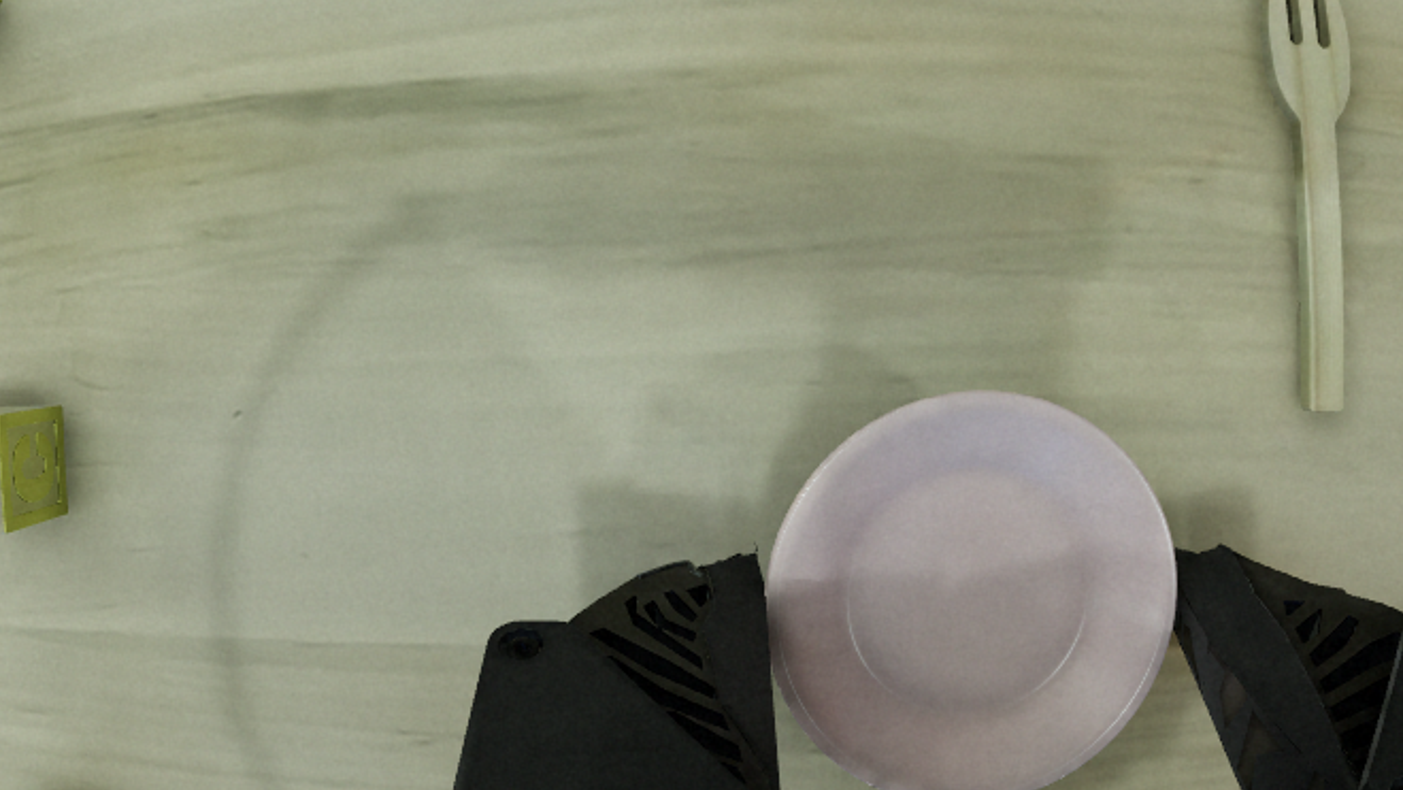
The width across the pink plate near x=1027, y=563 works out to 79mm.
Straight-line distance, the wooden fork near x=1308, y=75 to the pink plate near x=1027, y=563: 149mm.
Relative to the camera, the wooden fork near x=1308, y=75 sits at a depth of 226mm.
